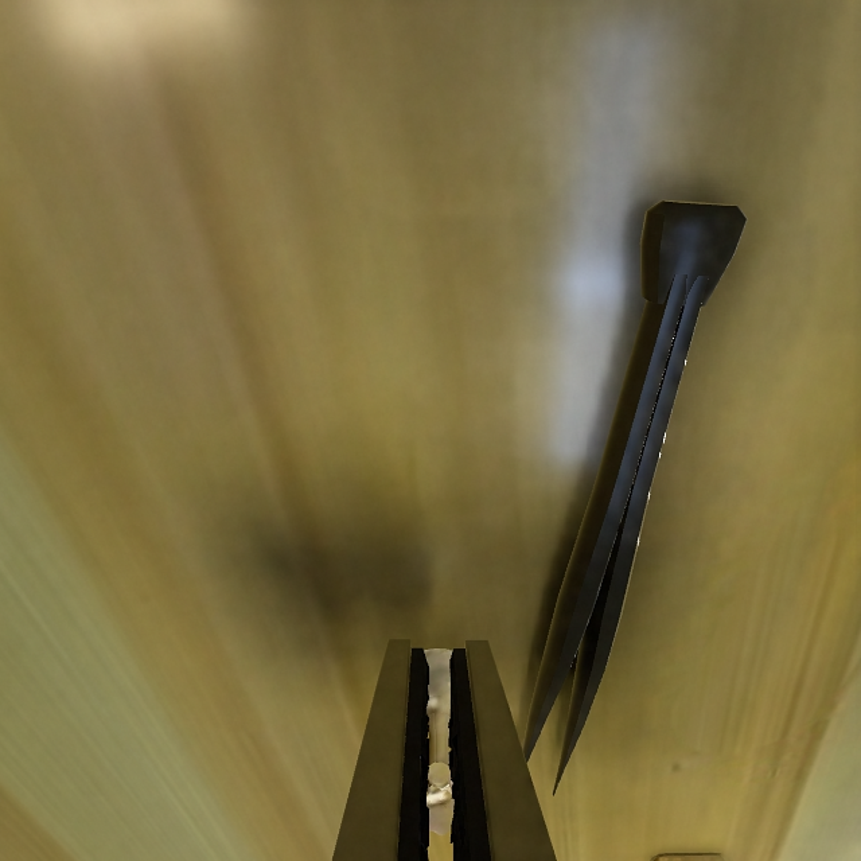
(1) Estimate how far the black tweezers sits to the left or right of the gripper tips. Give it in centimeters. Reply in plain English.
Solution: Should be 2.8 centimeters right.
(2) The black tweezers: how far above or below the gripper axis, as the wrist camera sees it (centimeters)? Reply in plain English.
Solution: 1.3 centimeters up in the tool frame.
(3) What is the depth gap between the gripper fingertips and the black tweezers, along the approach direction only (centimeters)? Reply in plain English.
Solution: Estimated 1.2 centimeters.
